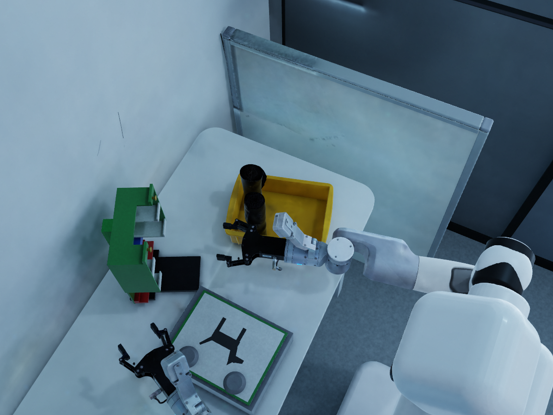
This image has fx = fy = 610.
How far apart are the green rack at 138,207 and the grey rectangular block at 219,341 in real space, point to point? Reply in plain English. Straight-line distance, the green rack at 138,207 to the grey rectangular block at 219,341: 0.35 m.
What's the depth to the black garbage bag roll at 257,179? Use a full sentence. The distance between the lens and the black garbage bag roll at 257,179 is 1.45 m.
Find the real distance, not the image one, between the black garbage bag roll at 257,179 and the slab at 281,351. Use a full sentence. The Euclidean distance from the black garbage bag roll at 257,179 to the slab at 281,351 measures 0.40 m.
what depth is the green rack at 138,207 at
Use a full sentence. From where the picture was taken, the green rack at 138,207 is about 1.37 m away.
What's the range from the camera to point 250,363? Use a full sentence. Point 250,363 lies at roughly 1.34 m from the camera.
